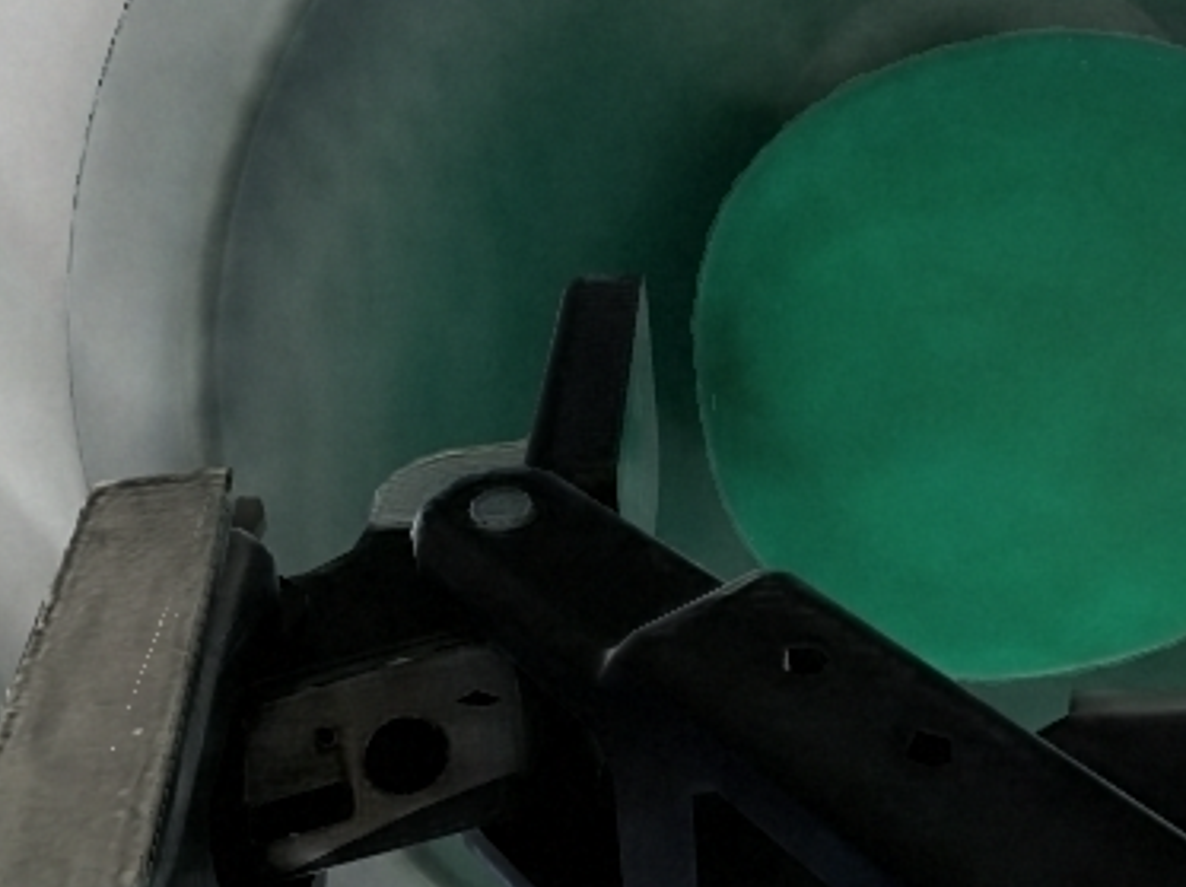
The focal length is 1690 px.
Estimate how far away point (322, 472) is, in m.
0.156
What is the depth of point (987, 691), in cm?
19.4
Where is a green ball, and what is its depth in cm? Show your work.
Pixel: (958, 449)
Edge pixels: (1007, 32), (1083, 673)
Apparent size = √((1083 − 1007)² + (673 − 32)²) = 645 px
True size ≈ 5.9 cm
Distance = focal length × true size / apparent size = 1690 × 5.9 / 645 = 15.5 cm
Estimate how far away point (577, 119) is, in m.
0.178
